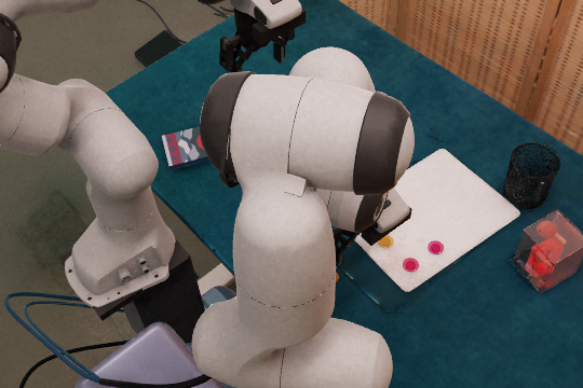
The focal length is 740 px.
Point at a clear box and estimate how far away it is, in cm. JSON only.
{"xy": [536, 250], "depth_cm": 129.7}
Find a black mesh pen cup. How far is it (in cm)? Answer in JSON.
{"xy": [520, 196], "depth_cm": 147.2}
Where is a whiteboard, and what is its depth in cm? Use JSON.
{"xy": [442, 198], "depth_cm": 148.6}
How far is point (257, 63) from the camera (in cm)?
179.2
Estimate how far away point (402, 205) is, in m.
1.21
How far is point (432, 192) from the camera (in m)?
1.50
